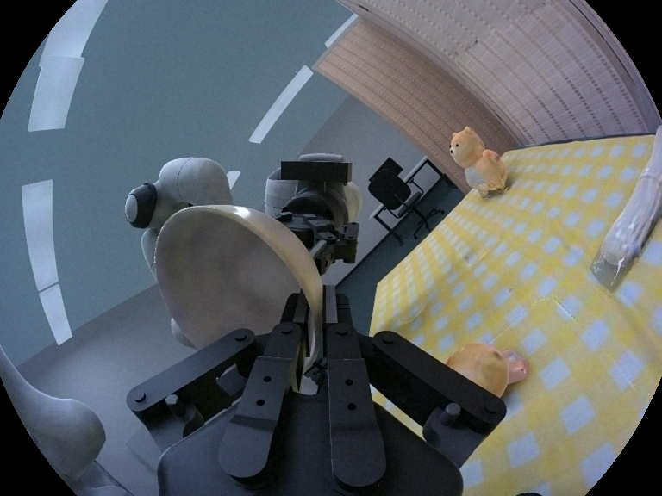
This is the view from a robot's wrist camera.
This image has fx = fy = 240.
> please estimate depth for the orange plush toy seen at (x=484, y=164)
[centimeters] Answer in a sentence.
The orange plush toy seen at (x=484, y=164) lies at roughly 49.7 cm from the camera.
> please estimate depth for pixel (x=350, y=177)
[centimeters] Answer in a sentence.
Pixel (x=350, y=177) lies at roughly 30.4 cm from the camera.
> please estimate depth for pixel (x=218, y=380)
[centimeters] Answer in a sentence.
Pixel (x=218, y=380) lies at roughly 8.8 cm from the camera.
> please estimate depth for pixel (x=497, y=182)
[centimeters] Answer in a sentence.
Pixel (x=497, y=182) lies at roughly 48.3 cm from the camera.
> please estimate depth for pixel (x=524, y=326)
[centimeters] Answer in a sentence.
Pixel (x=524, y=326) lies at roughly 21.6 cm from the camera.
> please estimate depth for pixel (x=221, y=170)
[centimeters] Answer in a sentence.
Pixel (x=221, y=170) lies at roughly 49.2 cm from the camera.
